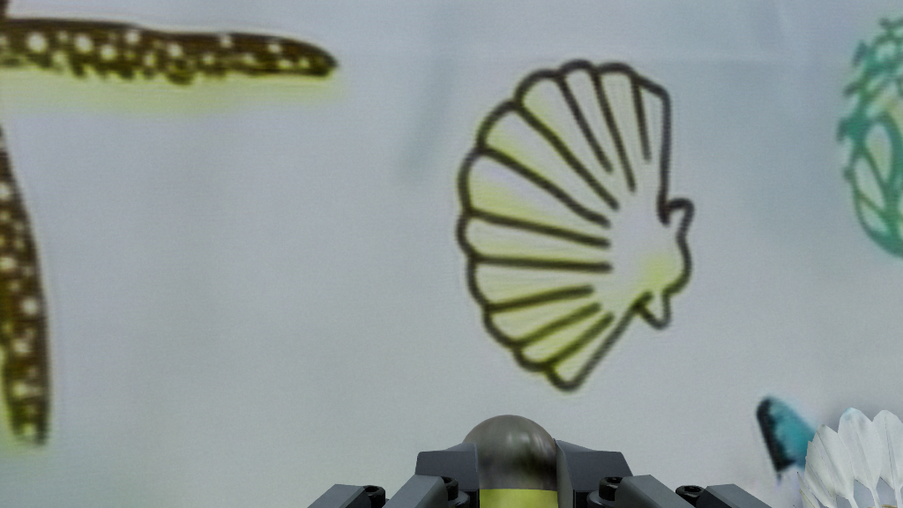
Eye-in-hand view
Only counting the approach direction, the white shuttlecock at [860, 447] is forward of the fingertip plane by 10.2 centimeters.
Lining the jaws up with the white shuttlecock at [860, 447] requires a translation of 13.0 centimeters right and 3.1 centimeters down.
